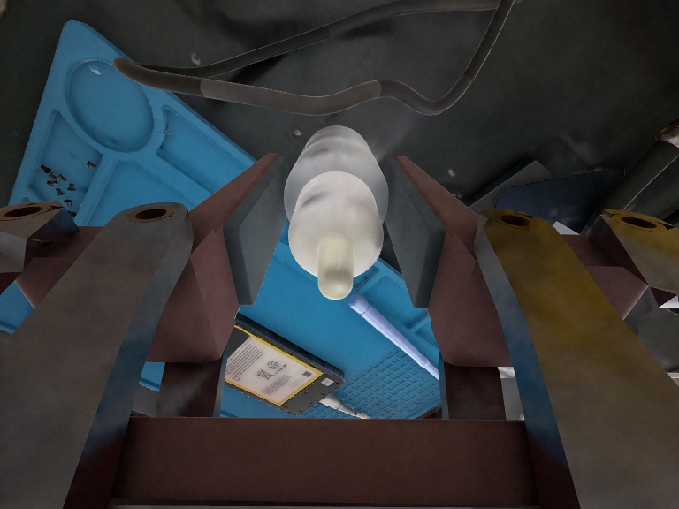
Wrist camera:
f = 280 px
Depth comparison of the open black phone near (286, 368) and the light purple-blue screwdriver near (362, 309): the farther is the open black phone.
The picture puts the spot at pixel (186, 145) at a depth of 15.1 cm.
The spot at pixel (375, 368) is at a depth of 24.8 cm.
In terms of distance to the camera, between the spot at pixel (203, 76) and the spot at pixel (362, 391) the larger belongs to the spot at pixel (362, 391).
